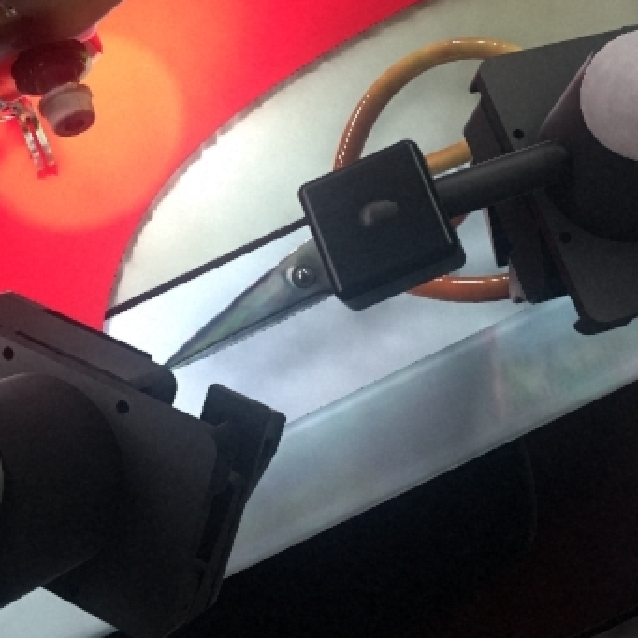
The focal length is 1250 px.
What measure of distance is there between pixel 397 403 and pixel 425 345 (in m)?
0.028

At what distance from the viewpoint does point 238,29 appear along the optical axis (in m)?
0.597

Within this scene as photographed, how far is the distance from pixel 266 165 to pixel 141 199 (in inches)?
2.40

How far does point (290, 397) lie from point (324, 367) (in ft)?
0.065

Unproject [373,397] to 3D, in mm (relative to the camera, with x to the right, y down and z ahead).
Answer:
(24, 34, 548)

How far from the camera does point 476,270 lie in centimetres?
55.5

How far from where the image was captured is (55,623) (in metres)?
0.563

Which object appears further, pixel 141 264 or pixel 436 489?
pixel 436 489

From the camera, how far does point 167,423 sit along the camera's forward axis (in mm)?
340

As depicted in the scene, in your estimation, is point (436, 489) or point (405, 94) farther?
point (436, 489)

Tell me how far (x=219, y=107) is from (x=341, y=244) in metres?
0.220

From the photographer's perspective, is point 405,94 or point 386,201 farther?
point 405,94

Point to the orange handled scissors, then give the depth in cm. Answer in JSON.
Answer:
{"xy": [285, 287], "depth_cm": 52.9}

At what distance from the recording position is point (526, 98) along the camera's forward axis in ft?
1.403

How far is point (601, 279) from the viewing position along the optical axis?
1.338 feet

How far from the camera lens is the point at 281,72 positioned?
0.588 m

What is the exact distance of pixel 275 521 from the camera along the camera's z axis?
22.04 inches

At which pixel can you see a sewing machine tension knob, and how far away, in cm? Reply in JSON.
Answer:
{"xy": [70, 109], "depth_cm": 44.4}

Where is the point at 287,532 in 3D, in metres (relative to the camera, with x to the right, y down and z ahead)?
(-0.014, 0.095, 0.563)
